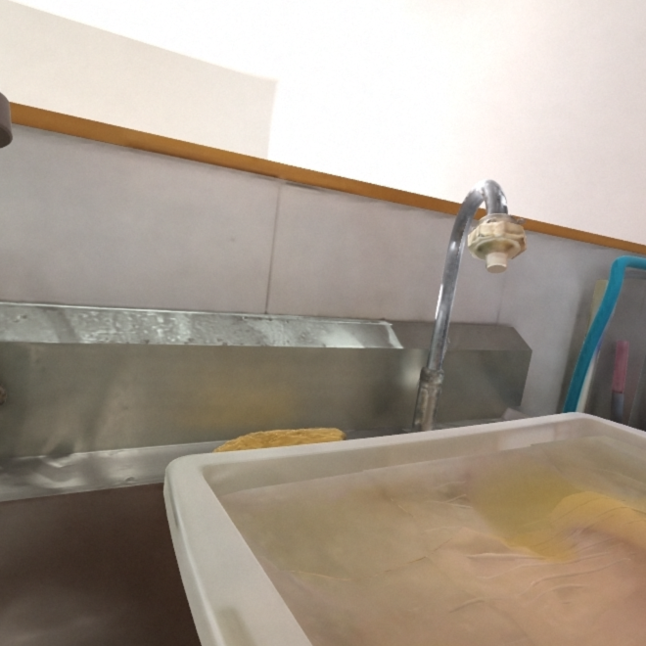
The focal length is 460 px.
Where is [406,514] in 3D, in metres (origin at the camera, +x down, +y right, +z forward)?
(0.132, 0.058, 0.319)

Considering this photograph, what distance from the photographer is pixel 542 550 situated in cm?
31.9

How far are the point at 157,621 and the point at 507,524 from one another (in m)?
0.324

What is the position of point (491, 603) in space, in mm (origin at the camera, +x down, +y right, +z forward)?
(155, 93, 255)

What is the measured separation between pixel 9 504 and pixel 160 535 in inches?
4.88

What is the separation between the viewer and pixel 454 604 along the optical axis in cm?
25.2

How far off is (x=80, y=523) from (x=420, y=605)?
0.279m

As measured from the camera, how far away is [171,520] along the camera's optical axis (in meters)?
0.252

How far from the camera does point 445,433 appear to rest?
1.428 feet

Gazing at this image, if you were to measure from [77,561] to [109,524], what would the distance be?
0.037 metres

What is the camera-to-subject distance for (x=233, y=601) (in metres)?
0.188

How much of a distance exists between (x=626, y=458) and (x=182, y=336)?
0.474 m

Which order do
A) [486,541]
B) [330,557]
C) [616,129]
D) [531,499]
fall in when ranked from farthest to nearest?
[616,129], [531,499], [486,541], [330,557]

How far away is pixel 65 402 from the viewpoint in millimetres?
419

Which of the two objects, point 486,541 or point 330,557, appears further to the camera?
point 486,541

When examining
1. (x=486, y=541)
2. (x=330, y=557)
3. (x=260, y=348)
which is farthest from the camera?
(x=260, y=348)

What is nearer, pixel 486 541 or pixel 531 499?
pixel 486 541

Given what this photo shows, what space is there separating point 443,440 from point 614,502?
14.1cm

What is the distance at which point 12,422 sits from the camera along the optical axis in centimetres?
40.1

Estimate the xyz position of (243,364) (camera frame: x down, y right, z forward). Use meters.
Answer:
(0.046, -0.087, 0.498)

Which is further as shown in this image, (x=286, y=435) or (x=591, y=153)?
(x=591, y=153)

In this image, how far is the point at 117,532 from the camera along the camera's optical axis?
386mm

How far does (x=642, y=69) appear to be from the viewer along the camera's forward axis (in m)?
1.675
